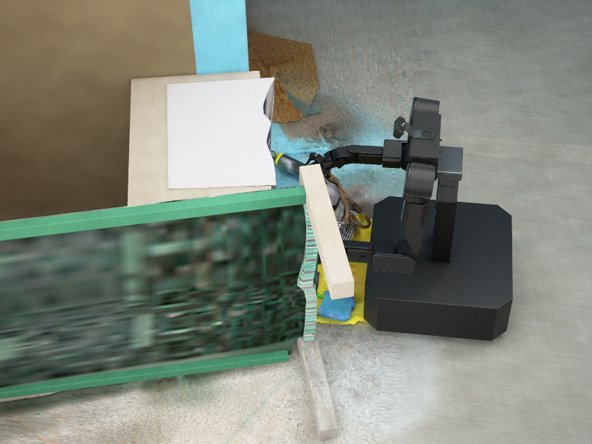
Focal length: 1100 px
> What depth does the camera see the grey wooden plank at pixel (323, 398) at?
a. 2.4 meters b. 7.9 meters c. 1.3 meters d. 4.3 meters
d. 4.3 meters
> How far away from the viewer does the point at (531, 112) sit?
a. 5.6 meters b. 3.3 meters
a. 5.6 meters
> Distance, the metal water bottle at pixel (285, 159) to the point at (522, 433)?
a. 1.8 meters b. 1.0 meters
a. 1.8 meters
> Where along the depth axis is the metal water bottle at pixel (285, 159), counting from the camera?
a. 5.3 meters b. 8.5 meters
a. 5.3 meters
> Which of the point at (416, 56) or the point at (378, 311) is the shorter distance from the camera?
a. the point at (416, 56) b. the point at (378, 311)
b. the point at (378, 311)
> which of the point at (473, 116) and the point at (457, 422) does the camera see from farther away
a. the point at (473, 116) b. the point at (457, 422)
a. the point at (473, 116)
> Compute the depth of the point at (330, 272) in camera coordinates.
a. 3.6 meters b. 6.6 meters c. 1.1 meters d. 2.0 meters
a. 3.6 meters
> Range to the point at (522, 433)?
a. 2.0 meters b. 9.3 meters c. 20.2 meters d. 4.3 meters
d. 4.3 meters
